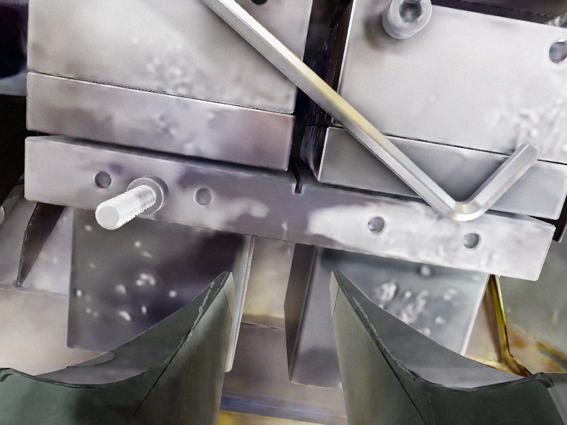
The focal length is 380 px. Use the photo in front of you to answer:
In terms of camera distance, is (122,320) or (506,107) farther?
(122,320)

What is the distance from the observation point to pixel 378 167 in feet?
0.558

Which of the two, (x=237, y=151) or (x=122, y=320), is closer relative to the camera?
(x=237, y=151)

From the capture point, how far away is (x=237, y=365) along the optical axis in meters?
0.414

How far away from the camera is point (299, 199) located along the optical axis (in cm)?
17.3

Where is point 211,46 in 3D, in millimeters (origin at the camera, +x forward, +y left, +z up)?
(158, 30, 69)

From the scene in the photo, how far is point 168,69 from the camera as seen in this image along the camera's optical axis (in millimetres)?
159

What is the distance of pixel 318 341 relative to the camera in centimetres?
20.7

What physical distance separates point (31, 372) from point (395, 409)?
0.395 metres

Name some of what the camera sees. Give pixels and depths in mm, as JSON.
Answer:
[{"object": "socket bolt", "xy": [412, 5], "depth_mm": 144}]

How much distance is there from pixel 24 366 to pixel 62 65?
0.325m

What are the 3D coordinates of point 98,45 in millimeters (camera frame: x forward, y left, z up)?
(157, 77, 69)

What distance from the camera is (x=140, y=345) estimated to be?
8.1 cm

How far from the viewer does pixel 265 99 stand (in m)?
0.163

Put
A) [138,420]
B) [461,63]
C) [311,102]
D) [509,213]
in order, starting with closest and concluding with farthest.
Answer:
1. [138,420]
2. [461,63]
3. [509,213]
4. [311,102]

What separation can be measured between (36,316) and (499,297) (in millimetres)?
600

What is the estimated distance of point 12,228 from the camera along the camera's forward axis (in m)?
0.530

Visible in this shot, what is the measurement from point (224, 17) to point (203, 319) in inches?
4.50
